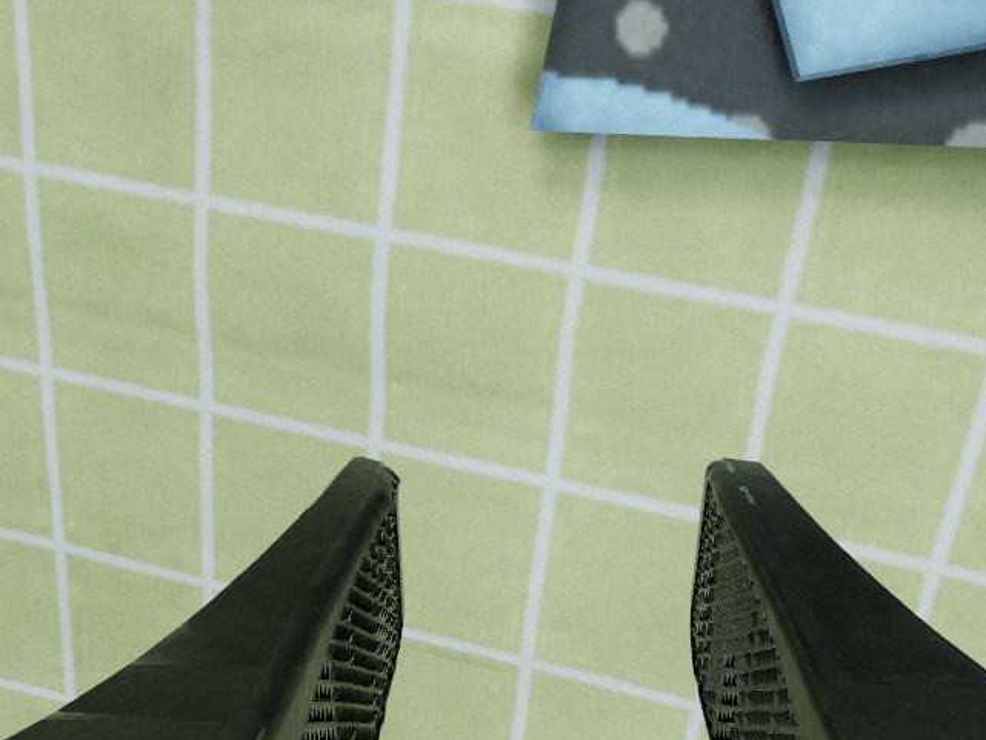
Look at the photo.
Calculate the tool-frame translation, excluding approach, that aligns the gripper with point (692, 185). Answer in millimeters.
Right by 24 millimetres, then up by 14 millimetres.
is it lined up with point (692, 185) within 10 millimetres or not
No.
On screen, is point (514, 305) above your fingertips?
Yes.
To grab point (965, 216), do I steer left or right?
Right.
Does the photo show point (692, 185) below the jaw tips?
No.
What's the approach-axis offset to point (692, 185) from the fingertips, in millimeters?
83 millimetres.
